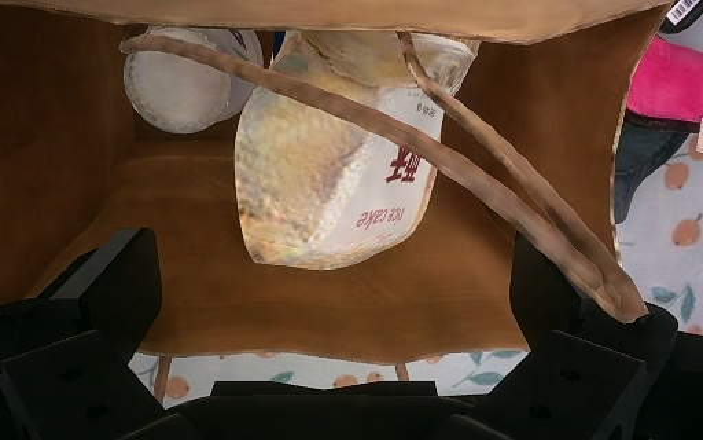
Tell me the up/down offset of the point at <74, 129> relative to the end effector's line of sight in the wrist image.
up: 0.9 cm
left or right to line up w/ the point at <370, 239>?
right
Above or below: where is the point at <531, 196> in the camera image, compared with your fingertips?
above
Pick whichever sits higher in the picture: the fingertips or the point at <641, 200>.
the point at <641, 200>
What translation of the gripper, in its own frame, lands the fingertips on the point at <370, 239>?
right: 1.1 cm, down: 2.5 cm, forward: 6.7 cm
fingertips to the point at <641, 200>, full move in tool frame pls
right: 22.7 cm, down: 8.8 cm, forward: 29.4 cm
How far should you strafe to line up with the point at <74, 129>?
left: 10.9 cm
